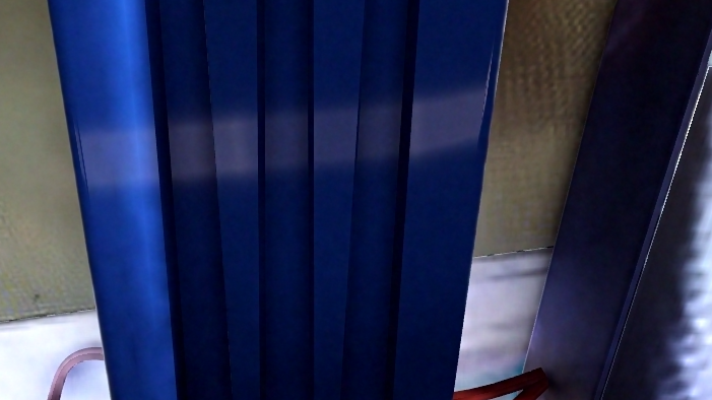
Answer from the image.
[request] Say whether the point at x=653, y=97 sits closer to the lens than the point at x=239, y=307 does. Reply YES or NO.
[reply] NO.
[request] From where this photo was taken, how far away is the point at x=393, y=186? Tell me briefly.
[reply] Looks like 2.6 inches.
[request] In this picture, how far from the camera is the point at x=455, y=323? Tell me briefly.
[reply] Somewhere near 3.0 inches.
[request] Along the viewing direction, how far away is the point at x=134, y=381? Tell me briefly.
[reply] Looks like 2.8 inches.
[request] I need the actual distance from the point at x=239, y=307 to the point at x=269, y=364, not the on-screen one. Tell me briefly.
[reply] The distance is about 0.6 inches.
